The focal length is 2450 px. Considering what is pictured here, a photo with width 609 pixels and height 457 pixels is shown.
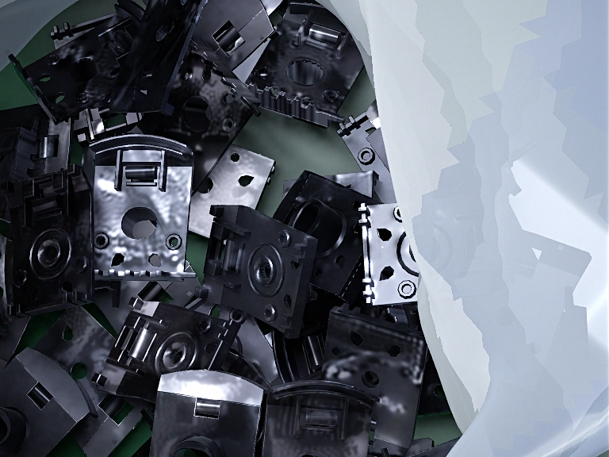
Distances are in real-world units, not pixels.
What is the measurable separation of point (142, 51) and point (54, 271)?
0.299 feet

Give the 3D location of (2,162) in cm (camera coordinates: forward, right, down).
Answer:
(94.1, -11.6, -2.5)

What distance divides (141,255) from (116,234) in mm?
13

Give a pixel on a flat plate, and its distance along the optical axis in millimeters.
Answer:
(140, 377), 902 millimeters

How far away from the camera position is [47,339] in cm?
93.6

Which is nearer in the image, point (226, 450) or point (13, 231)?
point (226, 450)

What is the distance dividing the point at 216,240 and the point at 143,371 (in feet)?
0.181

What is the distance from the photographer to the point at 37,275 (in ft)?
2.977

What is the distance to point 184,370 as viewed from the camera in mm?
890

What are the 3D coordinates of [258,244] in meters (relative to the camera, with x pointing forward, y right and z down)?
(0.887, -0.016, 0.006)

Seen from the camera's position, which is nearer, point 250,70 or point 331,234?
point 331,234

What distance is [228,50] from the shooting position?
3.086ft

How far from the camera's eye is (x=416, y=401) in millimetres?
856

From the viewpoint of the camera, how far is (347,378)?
864 mm

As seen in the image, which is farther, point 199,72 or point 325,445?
point 199,72

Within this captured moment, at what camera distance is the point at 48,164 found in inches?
37.07

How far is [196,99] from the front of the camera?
92.1cm

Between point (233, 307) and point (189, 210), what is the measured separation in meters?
0.040
